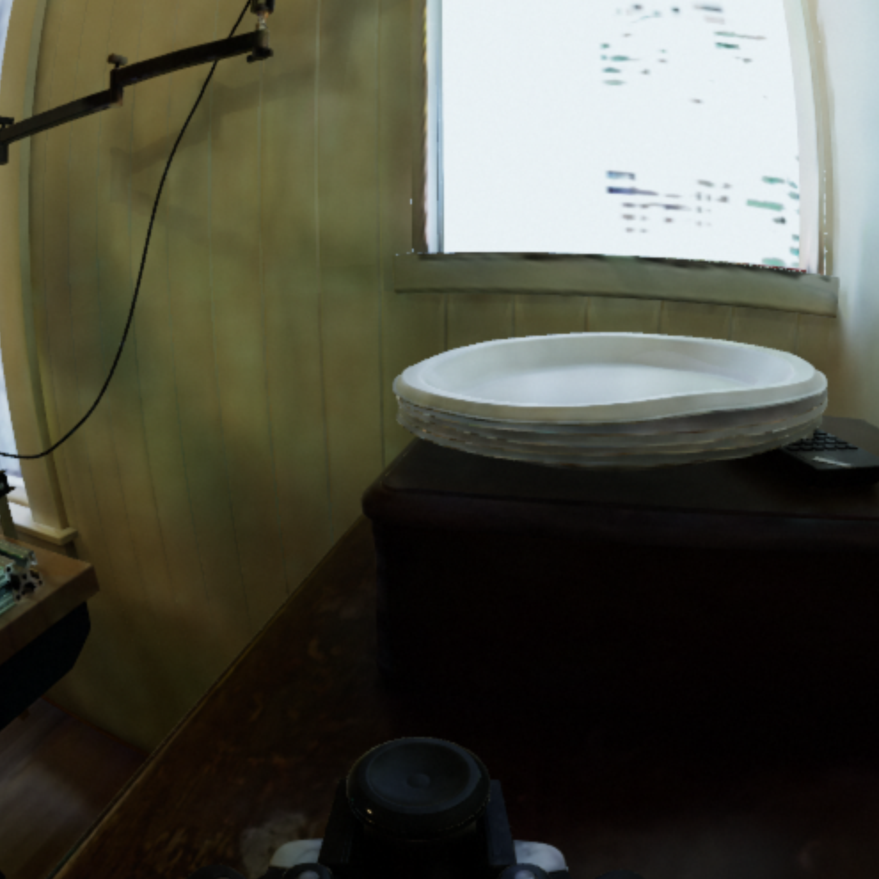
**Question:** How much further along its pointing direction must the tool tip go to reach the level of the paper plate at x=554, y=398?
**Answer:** 19.9 centimeters.

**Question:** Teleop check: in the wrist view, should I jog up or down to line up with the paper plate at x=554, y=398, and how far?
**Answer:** 12.4 centimeters up.

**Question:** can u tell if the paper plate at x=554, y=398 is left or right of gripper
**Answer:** Right.

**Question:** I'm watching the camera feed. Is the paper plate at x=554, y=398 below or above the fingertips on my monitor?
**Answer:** Above.

